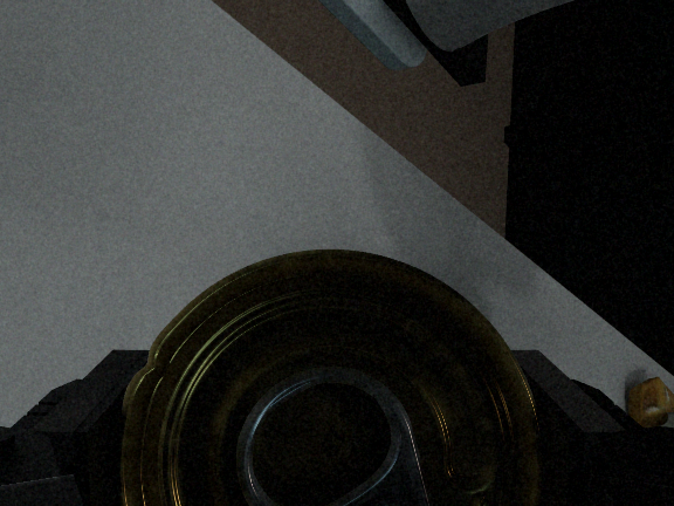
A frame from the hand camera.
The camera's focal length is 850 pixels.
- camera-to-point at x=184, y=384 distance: 108 mm.
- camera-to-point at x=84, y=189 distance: 328 mm.
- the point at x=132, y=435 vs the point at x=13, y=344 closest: The point at x=132, y=435.
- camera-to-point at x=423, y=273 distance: 107 mm.
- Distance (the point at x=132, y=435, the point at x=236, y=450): 13 mm.
